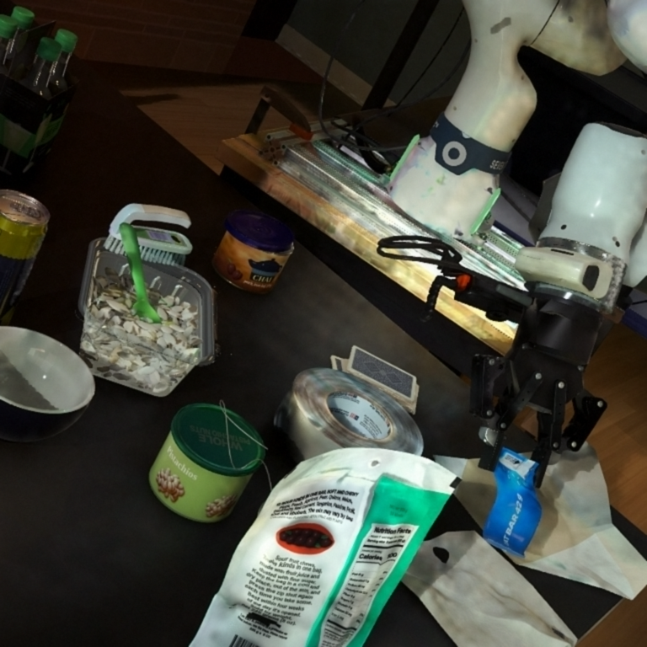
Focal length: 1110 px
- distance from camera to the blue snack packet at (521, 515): 1.04 m
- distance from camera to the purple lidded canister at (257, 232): 1.37 m
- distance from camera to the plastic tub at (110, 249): 1.18 m
